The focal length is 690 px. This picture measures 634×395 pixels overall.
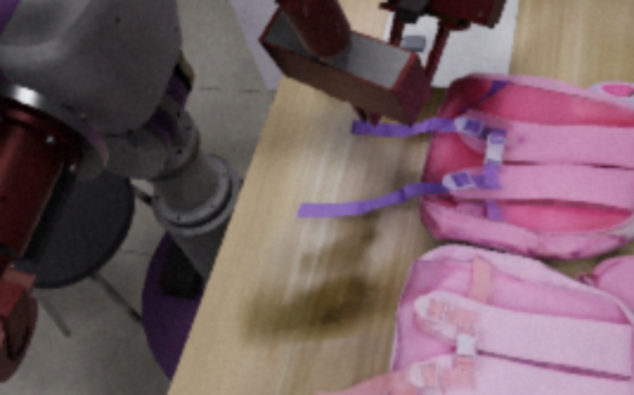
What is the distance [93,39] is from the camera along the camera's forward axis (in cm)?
67.2

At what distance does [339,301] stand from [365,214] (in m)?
0.14

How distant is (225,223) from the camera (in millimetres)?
1157

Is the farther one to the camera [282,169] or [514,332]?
[282,169]

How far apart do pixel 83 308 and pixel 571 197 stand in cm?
143.1

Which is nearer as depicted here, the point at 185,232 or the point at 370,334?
the point at 370,334

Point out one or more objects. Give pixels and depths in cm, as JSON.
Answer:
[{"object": "pink backpack", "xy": [500, 370], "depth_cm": 88.3}]

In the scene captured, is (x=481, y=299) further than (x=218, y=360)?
No

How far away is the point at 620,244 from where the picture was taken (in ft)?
3.07

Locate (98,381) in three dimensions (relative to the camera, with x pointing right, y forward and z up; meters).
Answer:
(-0.586, 1.816, -0.494)

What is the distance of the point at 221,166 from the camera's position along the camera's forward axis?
1165 millimetres

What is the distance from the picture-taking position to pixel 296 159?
3.748 feet

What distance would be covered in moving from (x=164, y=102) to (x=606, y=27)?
71.6 cm

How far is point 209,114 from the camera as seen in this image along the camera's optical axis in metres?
2.18

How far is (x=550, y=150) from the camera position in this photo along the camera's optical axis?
1.01 m

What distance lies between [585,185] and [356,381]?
40.2 centimetres

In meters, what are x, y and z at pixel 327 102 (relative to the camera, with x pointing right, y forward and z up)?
(0.016, 1.186, 0.161)

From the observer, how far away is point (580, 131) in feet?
3.32
